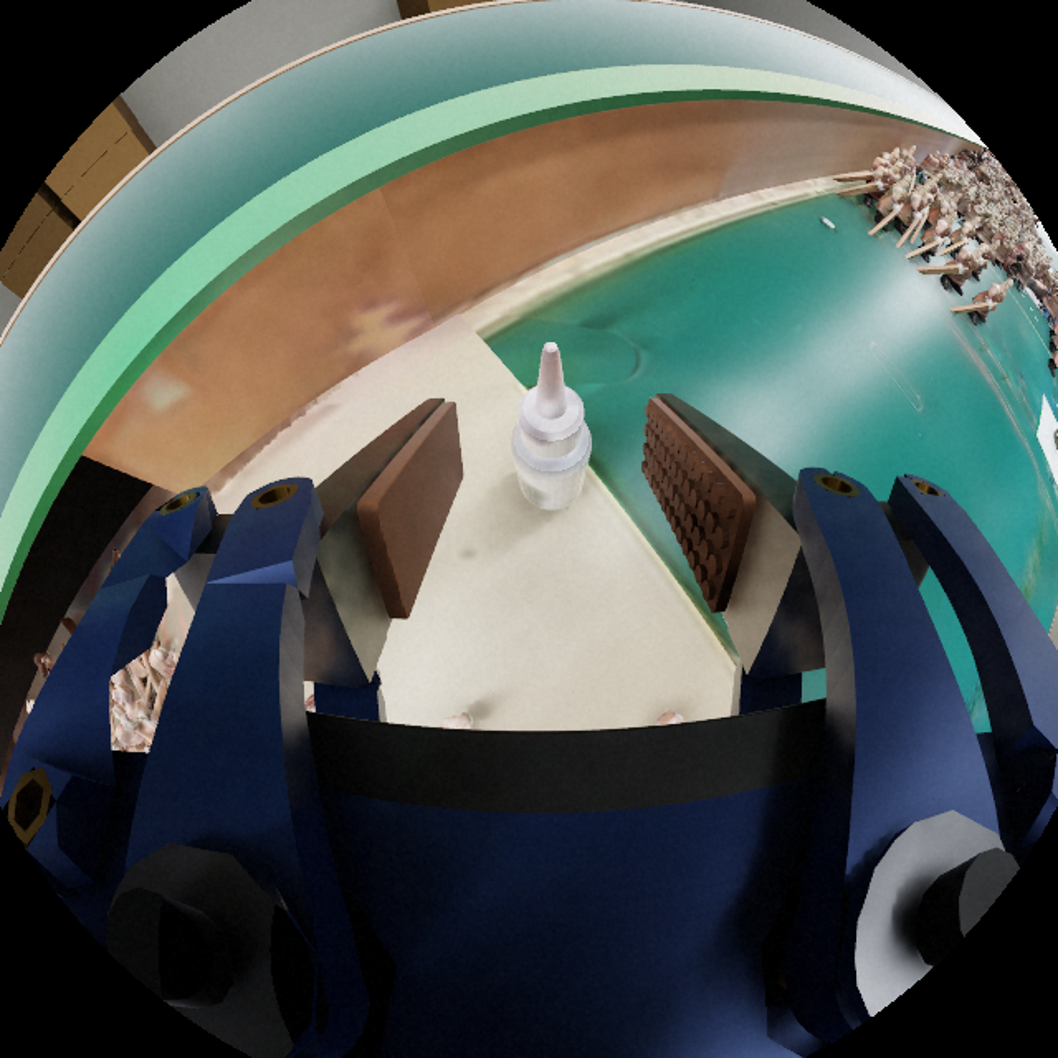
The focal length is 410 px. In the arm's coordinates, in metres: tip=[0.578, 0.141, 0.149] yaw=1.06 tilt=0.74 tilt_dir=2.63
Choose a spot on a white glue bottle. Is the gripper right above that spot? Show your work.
White glue bottle: at (556, 480)
Going straight down, the gripper lands at: (551, 497)
Gap right in the image ≈ 0.001 m
Gap up in the image ≈ -0.005 m (measured parallel to the ground, though from here the point appears above the landing spot)
Image right, in the arm's axes = (cos(yaw), sin(yaw)) = (cos(1.06), sin(1.06)) = (0.489, 0.872)
Image up, in the arm's axes = (-sin(yaw), cos(yaw)) = (-0.872, 0.489)
Move = gap right × image right + gap up × image up = 0.001 × (0.489, 0.872) + (-0.005) × (-0.872, 0.489) = (0.005, -0.002) m
New position = tip + move = (0.578, 0.141) + (0.005, -0.002) = (0.583, 0.139) m
Distance to move = √(0.005² + (-0.002)²) = 0.005 m
Lined up (within 0.02 m)? 0.005 < 0.02, so yes
